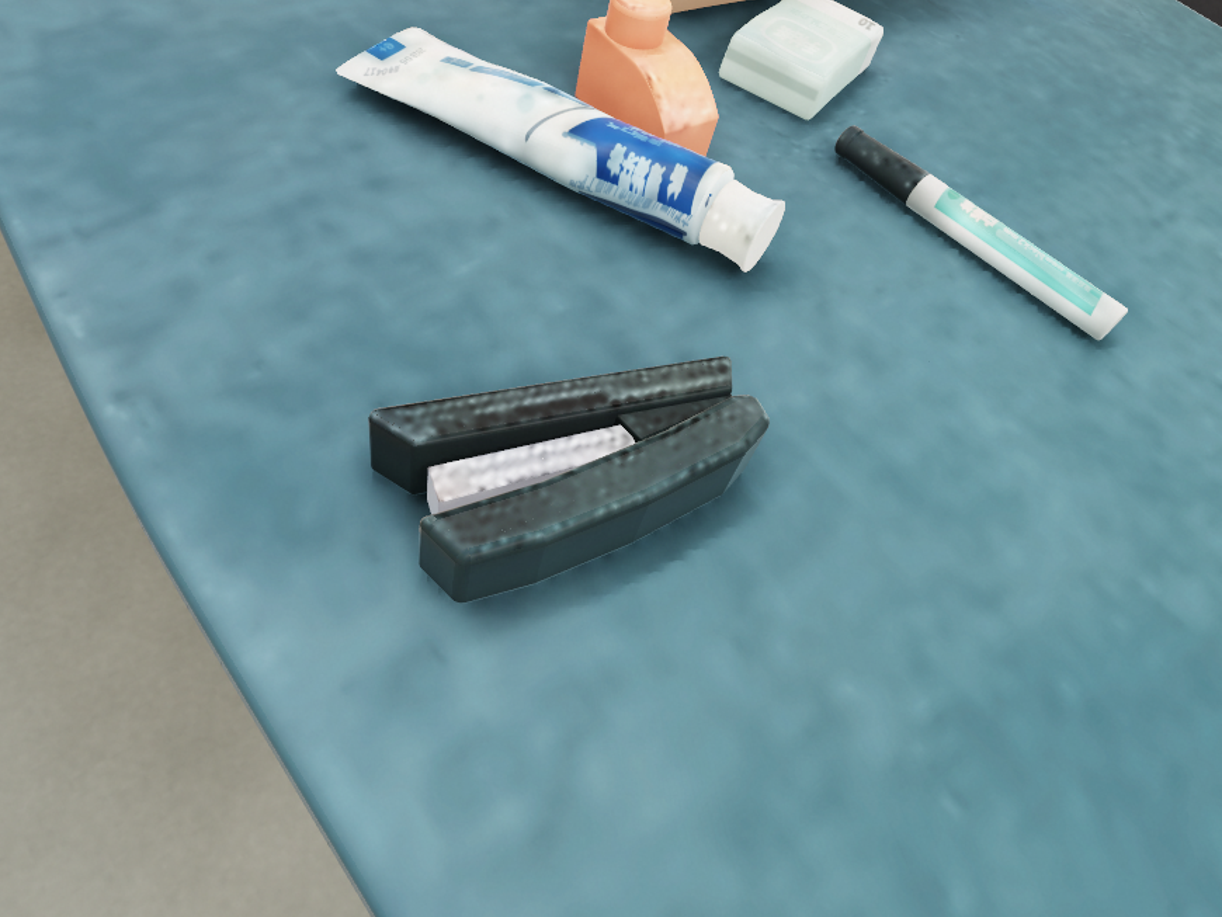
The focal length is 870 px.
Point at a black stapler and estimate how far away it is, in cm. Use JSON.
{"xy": [493, 524], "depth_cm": 23.9}
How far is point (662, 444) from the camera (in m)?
0.26
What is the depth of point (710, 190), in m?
0.33
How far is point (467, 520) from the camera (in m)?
0.24
